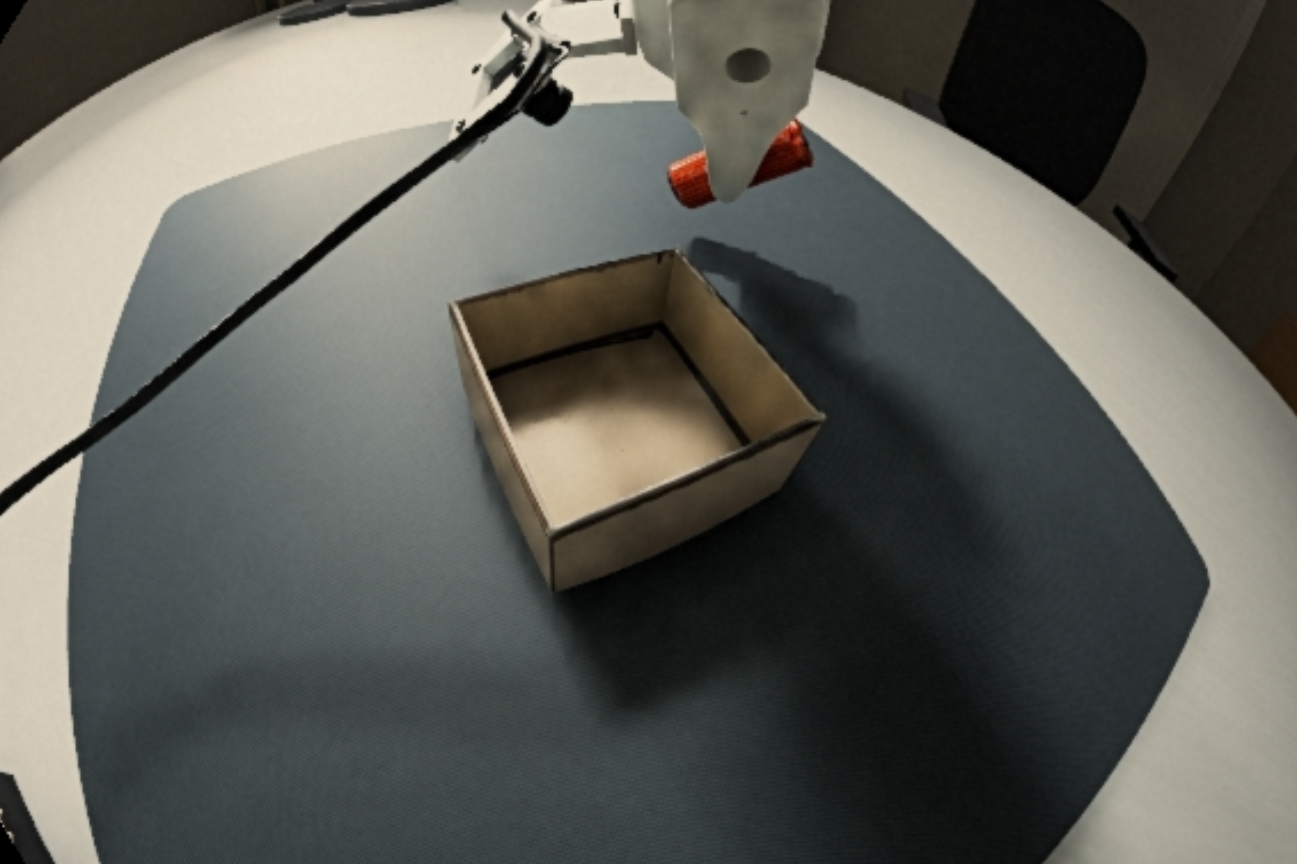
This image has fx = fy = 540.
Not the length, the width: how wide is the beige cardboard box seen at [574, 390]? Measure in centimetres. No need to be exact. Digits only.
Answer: 7
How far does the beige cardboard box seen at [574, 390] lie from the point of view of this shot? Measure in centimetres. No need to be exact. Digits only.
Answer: 14
